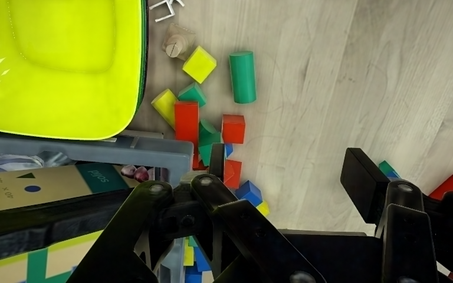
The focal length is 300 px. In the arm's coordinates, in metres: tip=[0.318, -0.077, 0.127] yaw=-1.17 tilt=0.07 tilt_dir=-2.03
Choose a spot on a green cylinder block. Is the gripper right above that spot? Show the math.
Green cylinder block: pixel (237, 65)
Where the gripper would land: (247, 68)
Offset right in the image ≈ -0.012 m
Offset up in the image ≈ 0.003 m
Image right, in the arm's axes = (cos(yaw), sin(yaw)) = (cos(-1.17), sin(-1.17)) = (0.390, -0.921)
Image up, in the arm's axes = (-sin(yaw), cos(yaw)) = (0.921, 0.390)
Move = offset right × image right + offset up × image up = -0.012 × (0.390, -0.921) + 0.003 × (0.921, 0.390) = (-0.002, 0.012) m
Target = tip + move = (0.318, -0.077) + (-0.002, 0.012) = (0.316, -0.065) m
Length of the move = √((-0.002)² + 0.012²) = 0.012 m
Lined up (within 0.02 m)? 0.012 < 0.02, so yes
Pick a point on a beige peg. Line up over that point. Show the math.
Beige peg: pixel (181, 48)
Where the gripper would land: (247, 68)
Offset right in the image ≈ -0.075 m
Offset up in the image ≈ 0.022 m
Image right, in the arm's axes = (cos(yaw), sin(yaw)) = (cos(-1.17), sin(-1.17)) = (0.390, -0.921)
Image up, in the arm's axes = (-sin(yaw), cos(yaw)) = (0.921, 0.390)
Move = offset right × image right + offset up × image up = -0.075 × (0.390, -0.921) + 0.022 × (0.921, 0.390) = (-0.009, 0.078) m
Target = tip + move = (0.318, -0.077) + (-0.009, 0.078) = (0.309, 0.001) m
Length of the move = √((-0.009)² + 0.078²) = 0.079 m
Lined up to begin with (within 0.02 m)? 0.079 ≥ 0.02, so no
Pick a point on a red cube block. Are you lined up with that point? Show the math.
Red cube block: pixel (228, 133)
Where the gripper would land: (247, 68)
Offset right in the image ≈ -0.019 m
Offset up in the image ≈ -0.086 m
Image right, in the arm's axes = (cos(yaw), sin(yaw)) = (cos(-1.17), sin(-1.17)) = (0.390, -0.921)
Image up, in the arm's axes = (-sin(yaw), cos(yaw)) = (0.921, 0.390)
Move = offset right × image right + offset up × image up = -0.019 × (0.390, -0.921) + (-0.086) × (0.921, 0.390) = (-0.087, -0.016) m
Target = tip + move = (0.318, -0.077) + (-0.087, -0.016) = (0.231, -0.093) m
Length of the move = √((-0.087)² + (-0.016)²) = 0.088 m
Lined up (within 0.02 m)? 0.088 ≥ 0.02, so no
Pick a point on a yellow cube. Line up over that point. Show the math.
Yellow cube: pixel (203, 62)
Where the gripper would land: (247, 68)
Offset right in the image ≈ -0.052 m
Offset up in the image ≈ 0.006 m
Image right, in the arm's axes = (cos(yaw), sin(yaw)) = (cos(-1.17), sin(-1.17)) = (0.390, -0.921)
Image up, in the arm's axes = (-sin(yaw), cos(yaw)) = (0.921, 0.390)
Move = offset right × image right + offset up × image up = -0.052 × (0.390, -0.921) + 0.006 × (0.921, 0.390) = (-0.015, 0.050) m
Target = tip + move = (0.318, -0.077) + (-0.015, 0.050) = (0.303, -0.027) m
Length of the move = √((-0.015)² + 0.050²) = 0.052 m
Lined up to begin with (within 0.02 m)? 0.052 ≥ 0.02, so no
